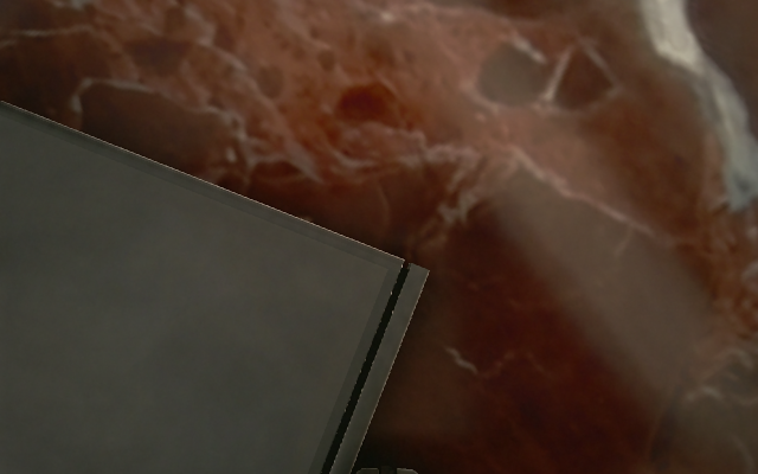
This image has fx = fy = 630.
Input: Sideways, where's the surface at (636,343) compared to the fingertips, in millimeters?
Output: 42 to the right
Input: How far ahead, along the approach direction, is the surface at (636,343) from the gripper fingers, in millimeters? Leave out the unit.
Output: 17
Input: Please estimate how far the surface at (257,162) lies ahead of the gripper tips along its pointing axis. [millimeters] Leave out the unit.
Output: 35
Input: How far should the end effector advance along its axis to be level with the surface at (707,234), in millimeters? Leave out the unit.
Output: 27
